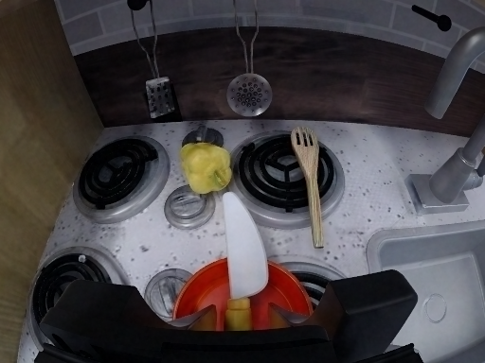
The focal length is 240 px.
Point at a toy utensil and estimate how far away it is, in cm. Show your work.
Pixel: (242, 238)
Opposite edges: (227, 261), (267, 261)
Apparent size = 267 − 227 = 40 px
True size ≈ 2.6 cm
Distance from the camera = focal length × true size ÷ apparent size = 240 × 2.6 ÷ 40 = 15.6 cm
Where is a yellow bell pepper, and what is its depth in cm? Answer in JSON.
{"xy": [204, 157], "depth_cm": 21.2}
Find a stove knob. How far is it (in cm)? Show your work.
Pixel: (189, 203)
Opposite edges: (174, 215), (197, 192)
Apparent size = √((197 − 174)² + (215 − 192)²) = 33 px
True size ≈ 3.1 cm
Distance from the camera = focal length × true size ÷ apparent size = 240 × 3.1 ÷ 33 = 22.5 cm
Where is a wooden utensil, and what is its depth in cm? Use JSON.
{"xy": [307, 160], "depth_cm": 24.4}
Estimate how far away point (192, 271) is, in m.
0.197
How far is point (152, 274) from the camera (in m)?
0.195
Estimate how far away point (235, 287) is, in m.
0.145
